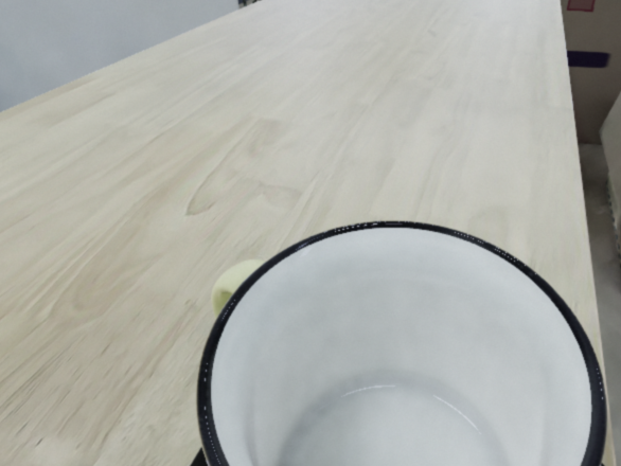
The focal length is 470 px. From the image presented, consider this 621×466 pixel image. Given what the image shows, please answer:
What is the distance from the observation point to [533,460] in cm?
13.4

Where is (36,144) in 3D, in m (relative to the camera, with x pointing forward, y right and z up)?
(0.416, -0.220, 0.076)

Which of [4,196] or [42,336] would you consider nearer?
[42,336]

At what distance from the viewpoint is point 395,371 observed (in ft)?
0.632

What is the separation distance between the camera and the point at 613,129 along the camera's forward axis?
117.9cm

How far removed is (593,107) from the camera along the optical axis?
1.558 m

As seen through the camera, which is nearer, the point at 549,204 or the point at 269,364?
the point at 269,364

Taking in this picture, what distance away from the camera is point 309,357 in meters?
0.172

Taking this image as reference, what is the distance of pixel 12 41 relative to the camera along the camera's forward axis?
1180 mm

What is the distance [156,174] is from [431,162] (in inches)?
8.15

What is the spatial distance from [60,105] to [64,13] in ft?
3.293

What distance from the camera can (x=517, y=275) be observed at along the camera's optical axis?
13.4 cm

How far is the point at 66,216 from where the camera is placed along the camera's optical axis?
0.332m

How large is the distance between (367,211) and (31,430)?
7.69 inches

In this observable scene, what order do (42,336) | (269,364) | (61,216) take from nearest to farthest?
(269,364)
(42,336)
(61,216)

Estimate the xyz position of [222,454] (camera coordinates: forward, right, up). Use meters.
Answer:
(0.104, -0.016, -0.043)

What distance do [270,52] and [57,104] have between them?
9.31 inches
